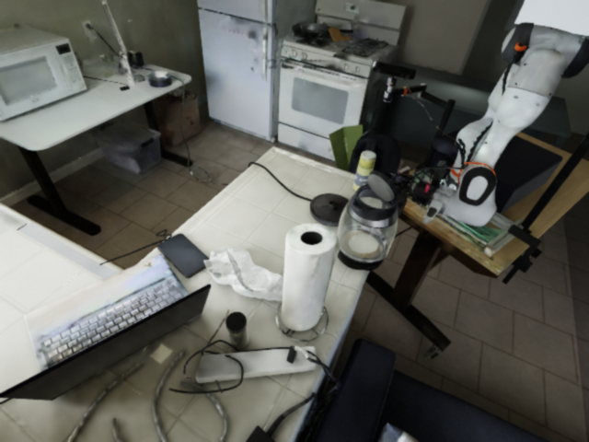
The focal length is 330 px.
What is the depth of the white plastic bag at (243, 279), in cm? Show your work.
Physical span ≈ 9.3 cm
Edges: (237, 292), (252, 261)
Apparent span = √((252 - 237)² + (292 - 261)²) = 34 px
Distance from the camera = focal length · physical span / apparent span = 330 · 9.3 / 34 = 90.3 cm
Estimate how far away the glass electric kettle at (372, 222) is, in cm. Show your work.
Physical span ≈ 14.9 cm
Edges: (342, 212), (396, 230)
Apparent span = √((396 - 342)² + (230 - 212)²) = 57 px
Distance from the camera = focal length · physical span / apparent span = 330 · 14.9 / 57 = 86.3 cm
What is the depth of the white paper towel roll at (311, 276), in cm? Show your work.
Physical span ≈ 9.9 cm
Edges: (283, 275), (330, 278)
Apparent span = √((330 - 283)² + (278 - 275)²) = 47 px
Distance from the camera = focal length · physical span / apparent span = 330 · 9.9 / 47 = 69.5 cm
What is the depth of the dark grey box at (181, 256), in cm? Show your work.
Physical span ≈ 8.6 cm
Edges: (173, 265), (194, 244)
Apparent span = √((194 - 173)² + (265 - 244)²) = 30 px
Distance from the camera = focal length · physical span / apparent span = 330 · 8.6 / 30 = 94.6 cm
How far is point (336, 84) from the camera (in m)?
2.586
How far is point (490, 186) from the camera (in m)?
0.948
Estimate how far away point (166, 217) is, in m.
2.375
